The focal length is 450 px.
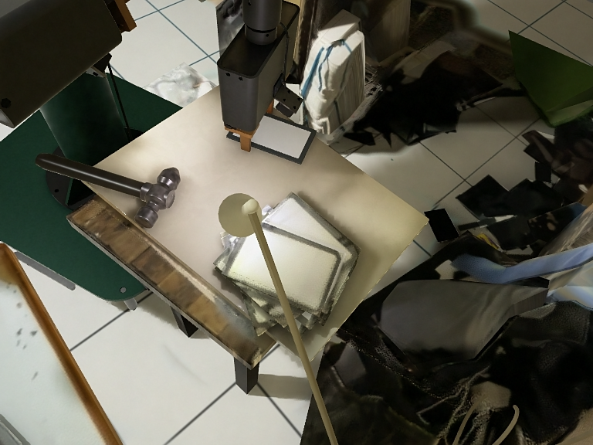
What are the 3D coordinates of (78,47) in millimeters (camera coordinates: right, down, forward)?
(-128, -102, 265)

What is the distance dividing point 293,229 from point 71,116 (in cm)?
50.8

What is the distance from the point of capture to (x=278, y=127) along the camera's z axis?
0.657m

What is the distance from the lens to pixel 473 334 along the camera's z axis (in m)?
0.939

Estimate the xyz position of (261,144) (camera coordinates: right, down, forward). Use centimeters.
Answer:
(-5.0, -11.0, 63.8)

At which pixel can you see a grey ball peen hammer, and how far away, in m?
(163, 192), 0.550 m

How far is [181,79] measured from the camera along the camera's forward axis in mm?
1423

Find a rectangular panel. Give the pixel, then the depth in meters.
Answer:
(272, 131), 0.651 meters

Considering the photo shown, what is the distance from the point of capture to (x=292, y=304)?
0.493 metres

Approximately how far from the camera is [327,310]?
1.630 feet

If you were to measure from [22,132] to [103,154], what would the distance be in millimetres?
311

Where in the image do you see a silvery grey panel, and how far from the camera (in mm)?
(266, 303), 497 mm

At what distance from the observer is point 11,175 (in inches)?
39.35

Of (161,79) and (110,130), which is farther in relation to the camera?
(161,79)

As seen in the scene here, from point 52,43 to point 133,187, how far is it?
12.51 inches

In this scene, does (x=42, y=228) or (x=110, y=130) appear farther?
(x=42, y=228)

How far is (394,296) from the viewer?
3.432 ft

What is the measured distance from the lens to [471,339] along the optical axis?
3.062 ft

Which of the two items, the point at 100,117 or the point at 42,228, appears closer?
the point at 100,117

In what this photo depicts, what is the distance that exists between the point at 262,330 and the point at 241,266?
0.075 meters
